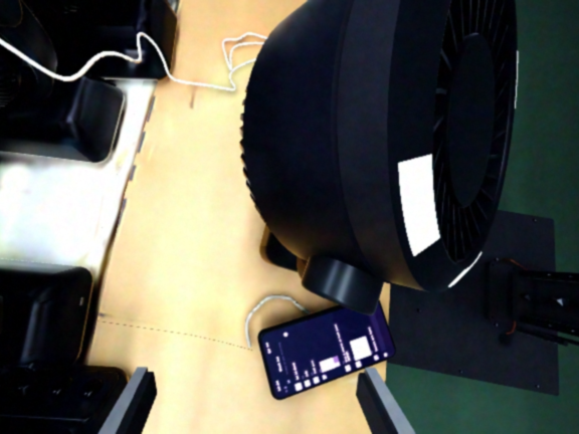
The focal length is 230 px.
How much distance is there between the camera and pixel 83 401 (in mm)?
209

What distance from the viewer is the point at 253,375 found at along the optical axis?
28.6cm

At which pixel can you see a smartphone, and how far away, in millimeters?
(293,346), 275 millimeters

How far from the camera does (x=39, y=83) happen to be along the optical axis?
203 mm

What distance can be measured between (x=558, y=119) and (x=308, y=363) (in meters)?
1.847

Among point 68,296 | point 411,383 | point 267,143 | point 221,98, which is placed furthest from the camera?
point 411,383

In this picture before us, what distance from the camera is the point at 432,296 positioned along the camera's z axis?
757 mm

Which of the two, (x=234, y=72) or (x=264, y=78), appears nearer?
(x=264, y=78)

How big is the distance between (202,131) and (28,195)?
0.269 metres

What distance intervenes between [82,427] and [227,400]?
151 mm

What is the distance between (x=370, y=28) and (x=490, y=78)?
10.3 cm

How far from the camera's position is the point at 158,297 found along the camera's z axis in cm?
28.0

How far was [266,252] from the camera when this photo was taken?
0.262 metres

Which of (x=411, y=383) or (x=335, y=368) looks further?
(x=411, y=383)

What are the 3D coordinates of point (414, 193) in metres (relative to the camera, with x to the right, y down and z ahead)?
(0.040, -0.008, 0.085)

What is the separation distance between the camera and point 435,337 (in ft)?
2.422

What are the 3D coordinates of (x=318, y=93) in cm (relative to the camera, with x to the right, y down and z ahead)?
(0.9, -4.6, 8.9)

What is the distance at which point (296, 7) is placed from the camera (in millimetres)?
386

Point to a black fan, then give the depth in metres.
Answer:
(392, 110), 0.075 metres
